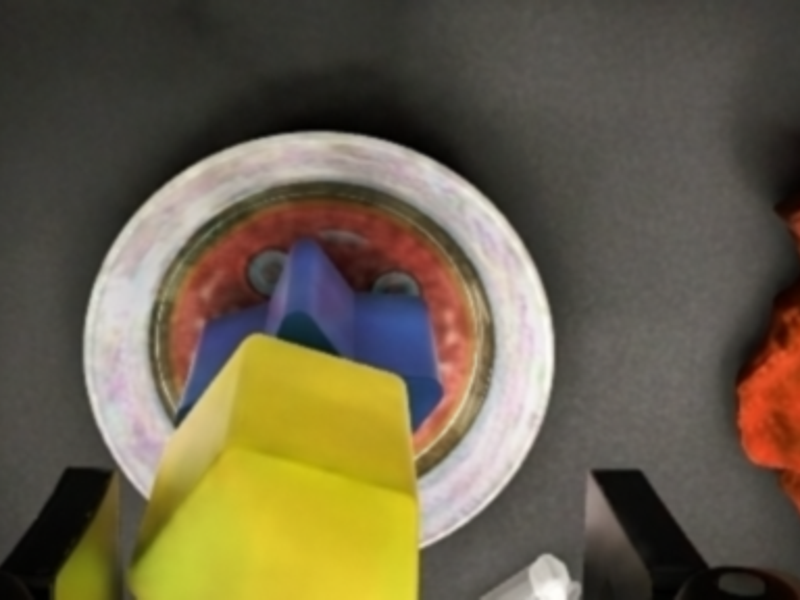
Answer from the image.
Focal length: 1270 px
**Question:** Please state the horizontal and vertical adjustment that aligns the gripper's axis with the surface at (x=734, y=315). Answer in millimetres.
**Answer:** 75 right; 14 up

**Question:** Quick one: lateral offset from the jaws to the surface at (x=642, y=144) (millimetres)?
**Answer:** 54 right

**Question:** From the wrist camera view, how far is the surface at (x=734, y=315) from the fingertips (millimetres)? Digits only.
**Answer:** 105

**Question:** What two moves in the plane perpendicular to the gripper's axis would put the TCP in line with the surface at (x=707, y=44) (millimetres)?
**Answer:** 64 right; 66 up

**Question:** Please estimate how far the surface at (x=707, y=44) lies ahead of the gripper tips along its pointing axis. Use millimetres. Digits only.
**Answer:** 65

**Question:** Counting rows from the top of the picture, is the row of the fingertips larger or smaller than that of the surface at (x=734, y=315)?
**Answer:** larger

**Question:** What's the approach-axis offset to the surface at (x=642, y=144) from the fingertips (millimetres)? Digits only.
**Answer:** 68

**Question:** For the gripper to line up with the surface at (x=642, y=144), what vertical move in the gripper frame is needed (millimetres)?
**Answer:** 48 up

